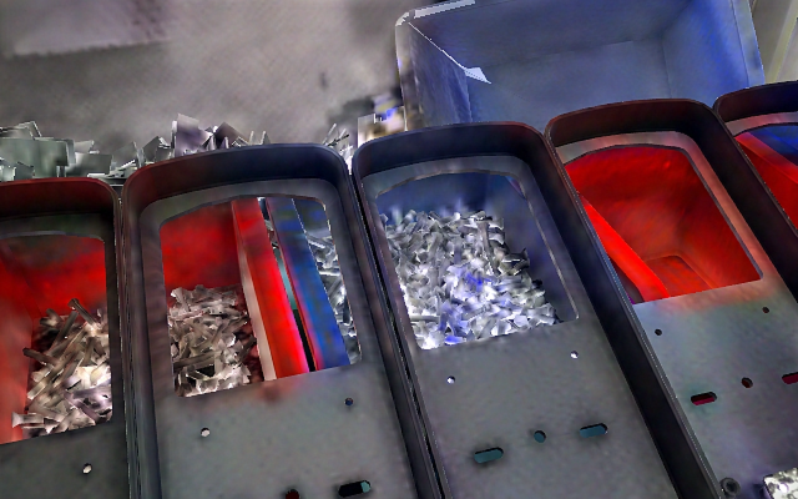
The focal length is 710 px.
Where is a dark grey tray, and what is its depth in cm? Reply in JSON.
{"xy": [235, 460], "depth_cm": 20.0}
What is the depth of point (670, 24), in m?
0.433
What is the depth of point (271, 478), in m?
0.198
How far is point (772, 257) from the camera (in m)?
0.261
